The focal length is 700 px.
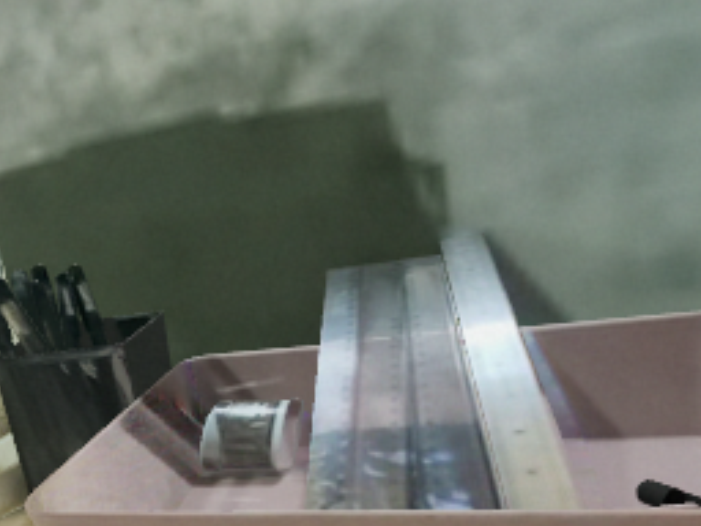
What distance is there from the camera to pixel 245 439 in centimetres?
39.2

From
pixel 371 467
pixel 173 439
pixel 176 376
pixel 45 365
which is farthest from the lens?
pixel 176 376

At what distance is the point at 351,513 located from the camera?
220 mm

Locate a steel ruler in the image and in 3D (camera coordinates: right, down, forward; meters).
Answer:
(496, 341), at (0.073, 0.044, 0.418)

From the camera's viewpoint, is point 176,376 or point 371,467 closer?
point 371,467

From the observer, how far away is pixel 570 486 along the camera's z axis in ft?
1.032

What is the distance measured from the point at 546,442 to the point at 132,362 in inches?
7.97

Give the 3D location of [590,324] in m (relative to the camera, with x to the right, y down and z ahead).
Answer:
(0.120, 0.036, 0.429)

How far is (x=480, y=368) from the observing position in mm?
397

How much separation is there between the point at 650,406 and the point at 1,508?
1.192ft

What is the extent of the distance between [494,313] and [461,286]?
0.133 feet

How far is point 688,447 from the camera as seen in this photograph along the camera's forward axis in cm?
40.6

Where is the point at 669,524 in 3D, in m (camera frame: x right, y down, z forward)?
(0.082, 0.072, 0.215)

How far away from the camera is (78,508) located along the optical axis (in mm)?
272

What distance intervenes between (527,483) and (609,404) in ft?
0.414

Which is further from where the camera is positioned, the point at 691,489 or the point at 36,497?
the point at 691,489

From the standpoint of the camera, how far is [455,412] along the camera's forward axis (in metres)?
0.360

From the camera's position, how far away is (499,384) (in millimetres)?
382
